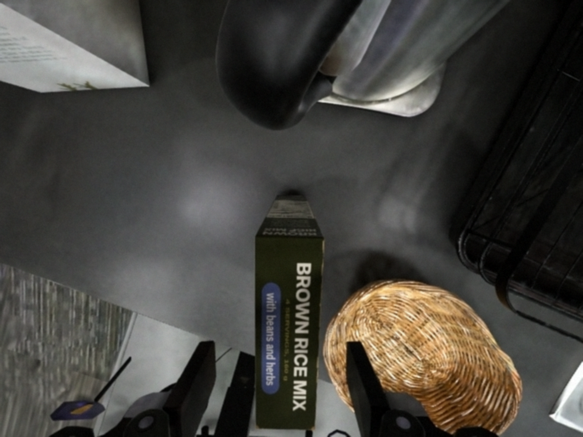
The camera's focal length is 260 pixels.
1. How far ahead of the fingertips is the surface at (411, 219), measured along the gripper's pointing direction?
~172 millimetres.
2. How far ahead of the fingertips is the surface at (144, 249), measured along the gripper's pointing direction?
~173 millimetres.
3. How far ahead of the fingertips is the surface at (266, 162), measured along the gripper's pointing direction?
~170 millimetres.
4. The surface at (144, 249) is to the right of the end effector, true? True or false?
False.
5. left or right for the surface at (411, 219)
Right.
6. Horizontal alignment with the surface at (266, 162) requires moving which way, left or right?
Left.
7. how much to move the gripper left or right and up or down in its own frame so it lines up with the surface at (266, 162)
22 millimetres to the left and 99 millimetres up.
